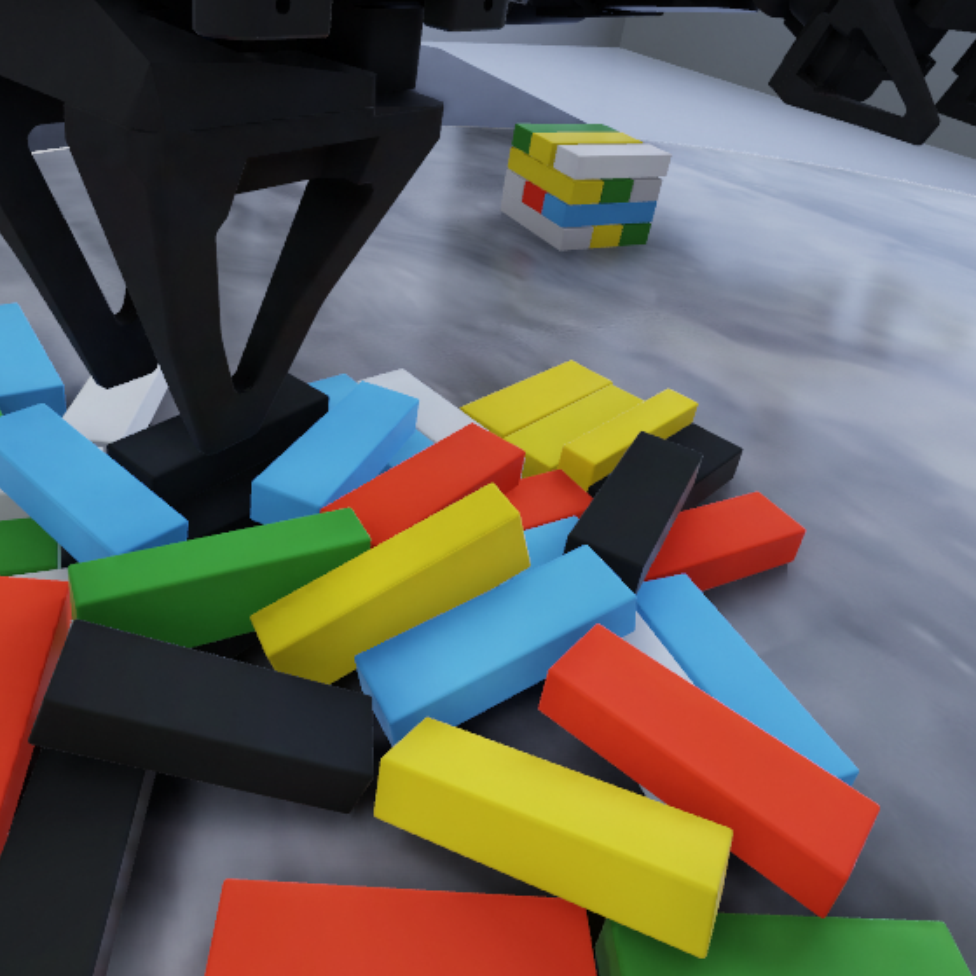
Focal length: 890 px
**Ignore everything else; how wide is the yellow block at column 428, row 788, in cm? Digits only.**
1.8

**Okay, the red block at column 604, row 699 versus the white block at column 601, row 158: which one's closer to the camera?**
red block

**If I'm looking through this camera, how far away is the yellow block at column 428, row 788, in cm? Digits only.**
13.4

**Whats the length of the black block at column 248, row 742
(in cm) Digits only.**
5.1

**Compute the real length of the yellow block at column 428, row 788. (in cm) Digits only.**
5.1

